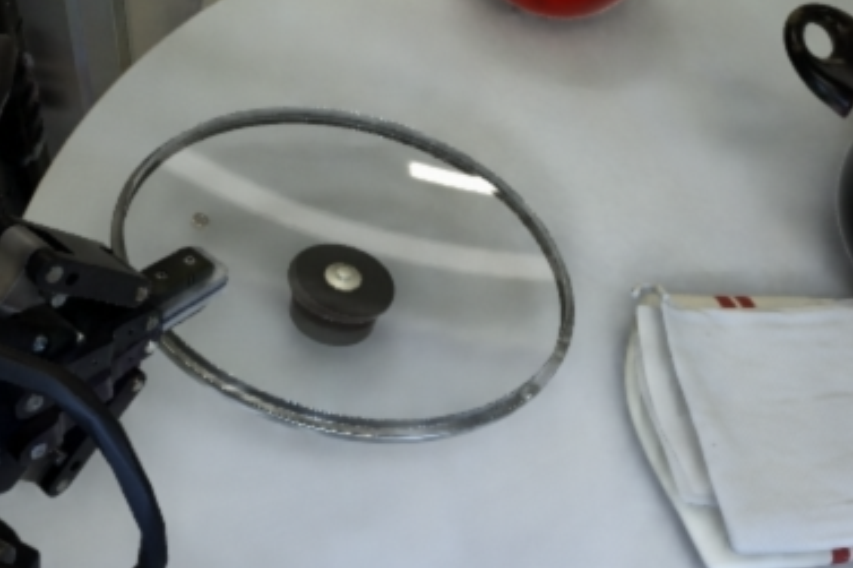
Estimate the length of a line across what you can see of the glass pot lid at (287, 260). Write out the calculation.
Physical span ≈ 24.5 cm
Opposite edges: (113, 217), (572, 332)
Span in the image = √((572 − 113)² + (332 − 217)²) = 473 px
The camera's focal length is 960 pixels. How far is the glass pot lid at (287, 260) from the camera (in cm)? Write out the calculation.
Distance = focal length × physical span / span in the image = 960 × 24.5 / 473 = 49.7 cm
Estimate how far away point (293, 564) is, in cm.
46.1
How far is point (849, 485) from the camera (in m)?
0.487
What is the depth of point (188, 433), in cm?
49.7
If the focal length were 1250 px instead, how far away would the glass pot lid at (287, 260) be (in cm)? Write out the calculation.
Distance = focal length × physical span / span in the image = 1250 × 24.5 / 473 = 64.7 cm
